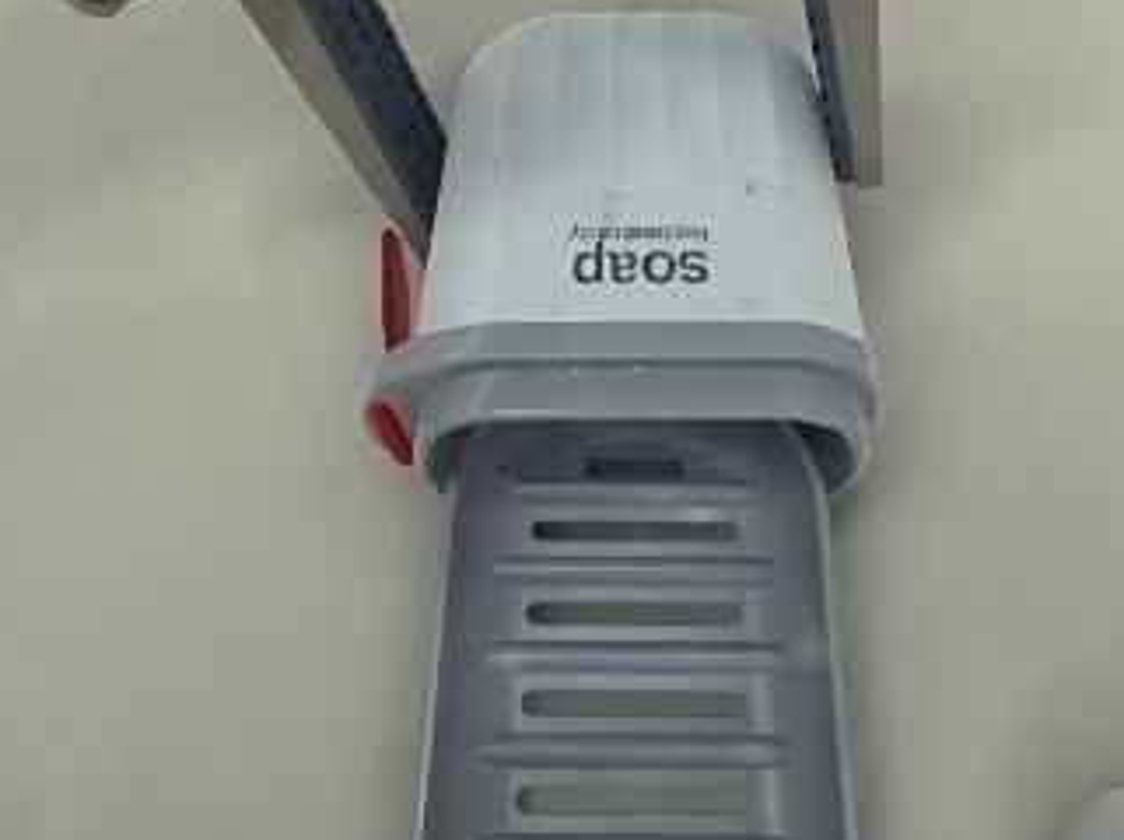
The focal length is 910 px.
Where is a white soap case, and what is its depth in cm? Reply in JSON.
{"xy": [621, 197], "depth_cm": 13.0}
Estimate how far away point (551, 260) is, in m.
0.124
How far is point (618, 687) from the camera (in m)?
0.131
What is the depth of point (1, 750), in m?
0.131
